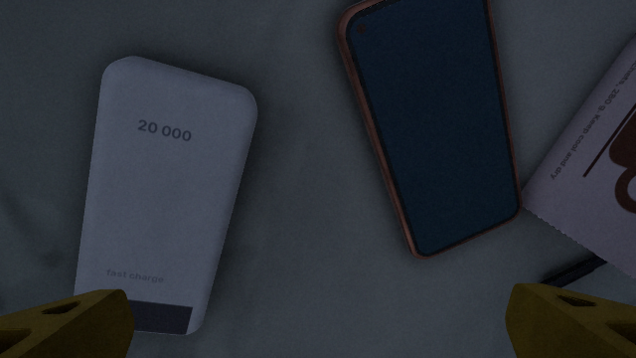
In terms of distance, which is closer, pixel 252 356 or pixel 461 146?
pixel 461 146

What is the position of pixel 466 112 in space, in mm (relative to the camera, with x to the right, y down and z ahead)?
(84, -37, 216)

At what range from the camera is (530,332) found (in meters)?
0.086

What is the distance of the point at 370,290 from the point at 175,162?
0.524 feet

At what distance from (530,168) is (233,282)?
20.7 cm

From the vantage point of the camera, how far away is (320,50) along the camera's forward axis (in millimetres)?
199

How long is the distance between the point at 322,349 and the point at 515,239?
160 millimetres

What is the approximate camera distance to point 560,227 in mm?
228

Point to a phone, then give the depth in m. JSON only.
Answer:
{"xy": [447, 114], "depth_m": 0.215}

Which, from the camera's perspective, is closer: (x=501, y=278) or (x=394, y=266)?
(x=394, y=266)

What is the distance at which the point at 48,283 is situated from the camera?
21.9 centimetres

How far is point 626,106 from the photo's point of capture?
218 millimetres

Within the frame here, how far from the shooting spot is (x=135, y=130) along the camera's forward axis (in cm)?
17.0

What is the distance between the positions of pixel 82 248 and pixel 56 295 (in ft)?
0.202

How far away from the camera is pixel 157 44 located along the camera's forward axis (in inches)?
7.22

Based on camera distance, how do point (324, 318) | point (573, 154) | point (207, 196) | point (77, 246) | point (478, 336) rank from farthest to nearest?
1. point (478, 336)
2. point (324, 318)
3. point (573, 154)
4. point (77, 246)
5. point (207, 196)

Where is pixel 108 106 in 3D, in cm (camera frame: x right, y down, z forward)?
(-9.0, -3.1, 16.5)

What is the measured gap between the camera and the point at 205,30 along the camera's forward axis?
185 mm

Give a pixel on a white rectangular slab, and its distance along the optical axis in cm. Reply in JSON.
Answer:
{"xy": [142, 126], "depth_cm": 17.0}
